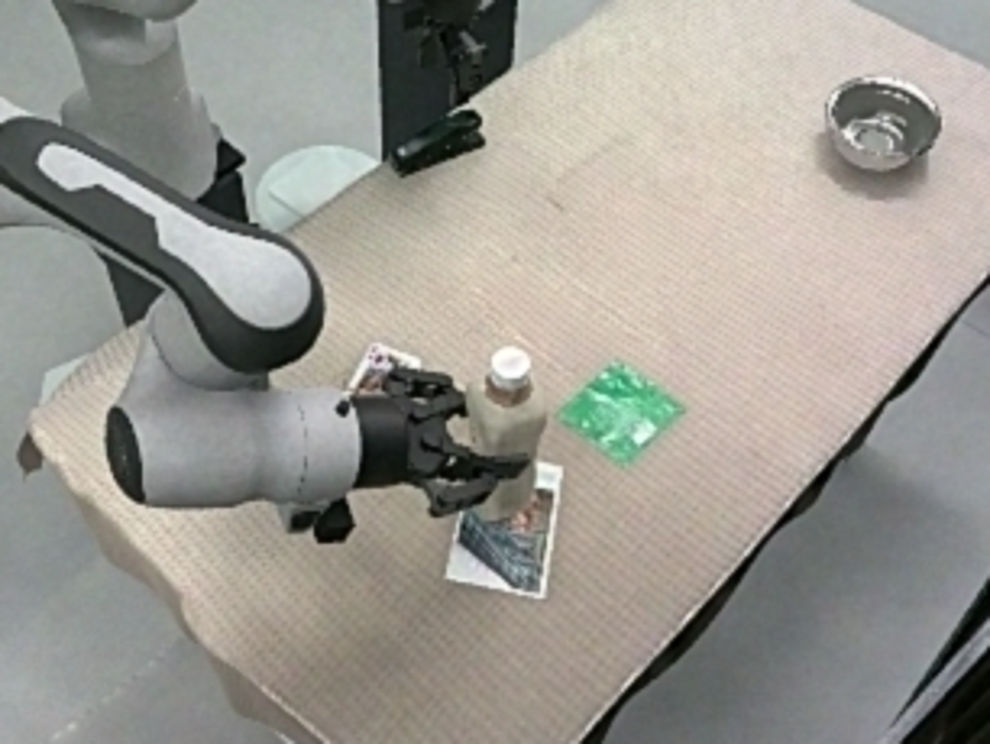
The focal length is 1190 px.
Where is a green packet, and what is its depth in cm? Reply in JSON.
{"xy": [622, 431], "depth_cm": 118.4}
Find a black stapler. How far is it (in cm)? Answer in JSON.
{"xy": [422, 156], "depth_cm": 141.1}
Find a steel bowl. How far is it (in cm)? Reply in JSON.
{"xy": [891, 105], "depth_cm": 144.7}
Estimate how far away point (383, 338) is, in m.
1.267
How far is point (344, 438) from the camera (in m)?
0.899
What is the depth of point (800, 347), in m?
1.255
